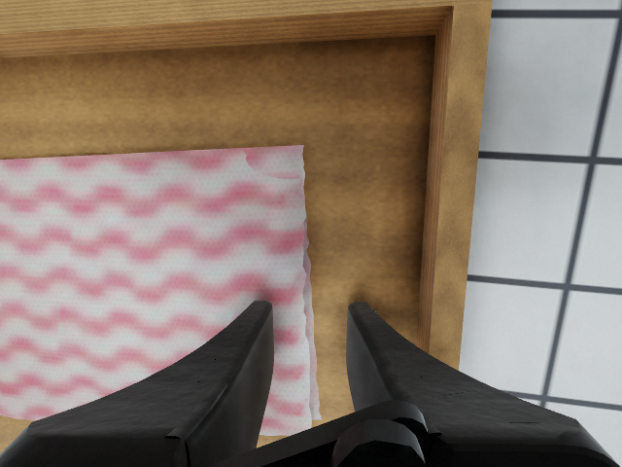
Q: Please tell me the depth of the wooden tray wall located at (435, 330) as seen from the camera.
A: 3.5 inches.
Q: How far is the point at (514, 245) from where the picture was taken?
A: 4.1 inches.
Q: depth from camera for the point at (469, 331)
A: 4.4 inches.
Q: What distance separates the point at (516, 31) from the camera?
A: 3.7 inches.
